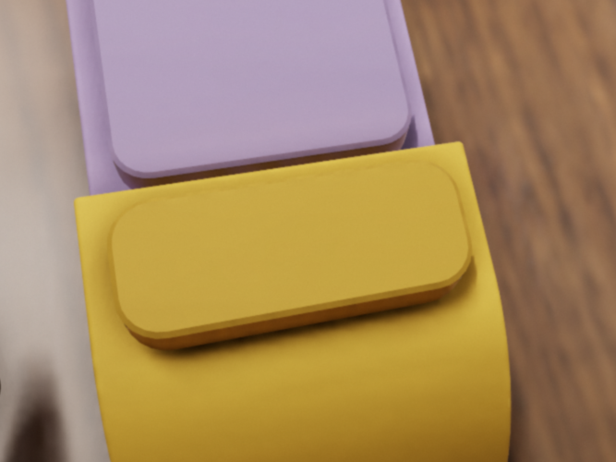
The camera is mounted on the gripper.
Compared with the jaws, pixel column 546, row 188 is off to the right.
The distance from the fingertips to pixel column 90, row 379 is 35 millimetres.
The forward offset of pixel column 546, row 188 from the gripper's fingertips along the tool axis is 34 millimetres.
